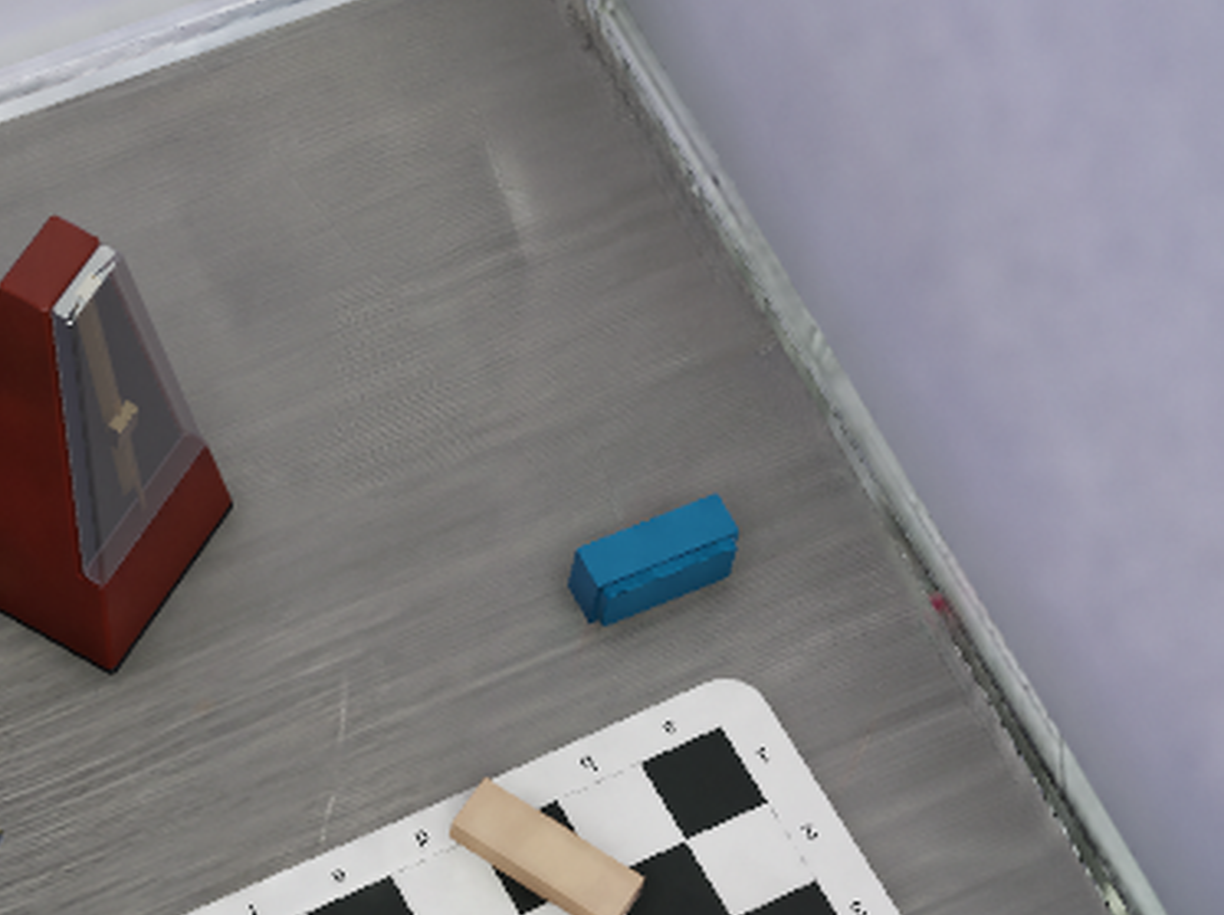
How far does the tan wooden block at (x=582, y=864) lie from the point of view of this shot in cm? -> 167 cm
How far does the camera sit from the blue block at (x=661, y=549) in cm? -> 172 cm
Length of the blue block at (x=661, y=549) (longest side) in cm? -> 7 cm
